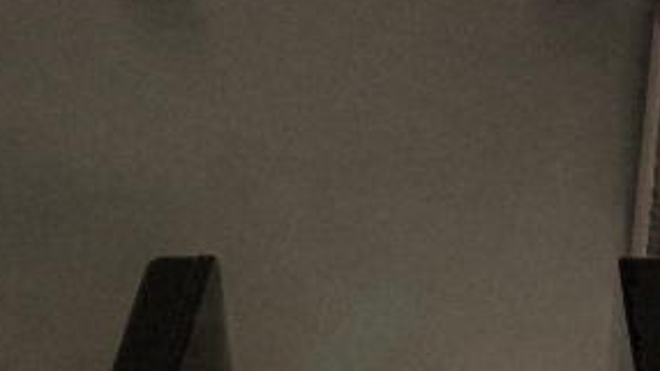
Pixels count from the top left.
Prompt: Pixel <146, 289> is less than 2.8 in from camera, true? Answer yes or no.
Response: No.

Prompt: Pixel <391, 51> is less than 4 in from camera, true? Answer yes or no.
Response: No.

Prompt: Pixel <61, 335> is less than 20 in from camera, true? Answer yes or no.
Response: Yes.

Prompt: Pixel <651, 47> is less than 10 in from camera, true? Answer yes or no.
Response: Yes.

Prompt: Pixel <294, 197> is less than 12 in from camera, true? Answer yes or no.
Response: Yes.

Prompt: Pixel <264, 33> is less than 5.4 in from camera, true? Answer yes or no.
Response: No.

Prompt: Camera-to-pixel <418, 33> range? (in inches) Tell me briefly.
Response: That's 6.7 in.

